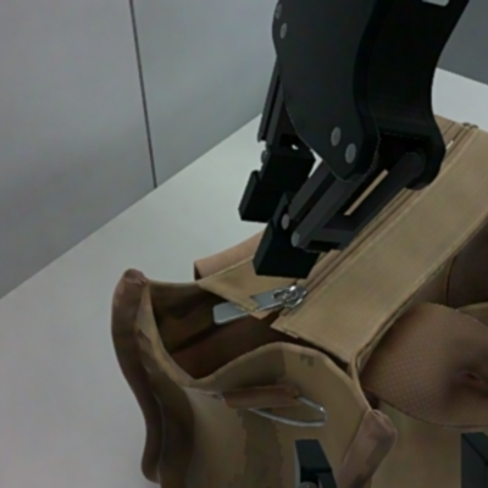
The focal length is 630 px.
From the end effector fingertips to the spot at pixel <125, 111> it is 17.3 inches.
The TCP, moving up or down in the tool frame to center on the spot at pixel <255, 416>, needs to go 0.7 inches down.
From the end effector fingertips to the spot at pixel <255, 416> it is 3.9 inches.
